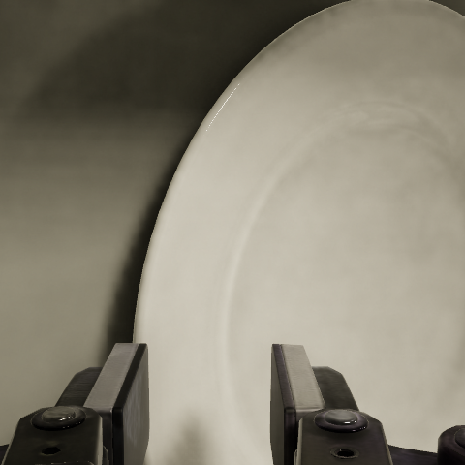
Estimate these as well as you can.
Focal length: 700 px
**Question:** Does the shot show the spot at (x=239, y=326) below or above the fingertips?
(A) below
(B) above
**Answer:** B

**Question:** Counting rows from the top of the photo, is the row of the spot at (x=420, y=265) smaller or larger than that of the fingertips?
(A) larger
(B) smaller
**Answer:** B

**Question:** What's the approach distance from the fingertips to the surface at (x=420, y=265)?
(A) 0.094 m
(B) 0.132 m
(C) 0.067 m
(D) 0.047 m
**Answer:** A

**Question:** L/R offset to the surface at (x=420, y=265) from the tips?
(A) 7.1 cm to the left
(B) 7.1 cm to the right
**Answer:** B

